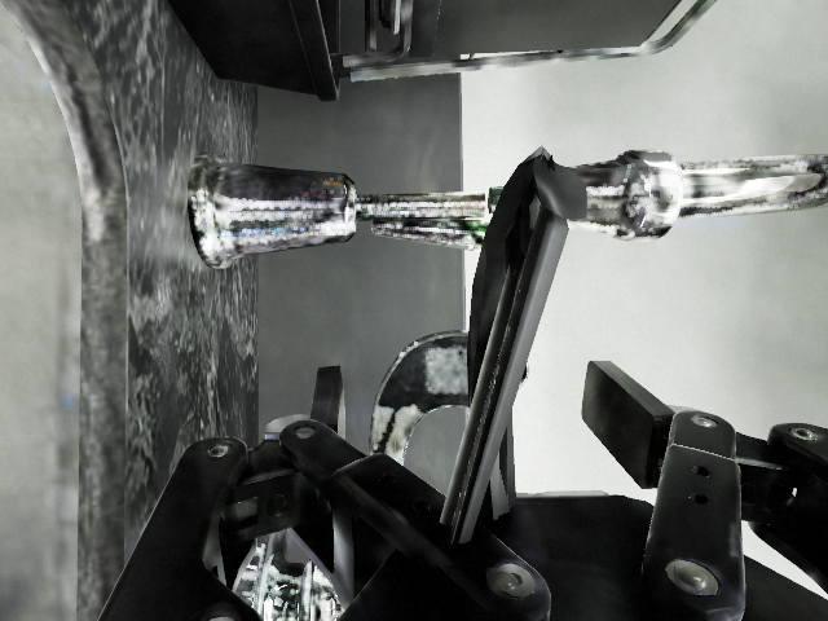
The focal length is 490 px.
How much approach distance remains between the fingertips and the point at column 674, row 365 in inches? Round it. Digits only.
3
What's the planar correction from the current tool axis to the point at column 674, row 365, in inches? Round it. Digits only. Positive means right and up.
(+5, -1)
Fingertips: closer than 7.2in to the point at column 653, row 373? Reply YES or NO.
YES
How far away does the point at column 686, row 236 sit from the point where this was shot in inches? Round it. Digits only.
10
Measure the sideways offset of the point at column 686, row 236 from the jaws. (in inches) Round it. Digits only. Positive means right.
+5
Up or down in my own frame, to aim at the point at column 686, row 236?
up
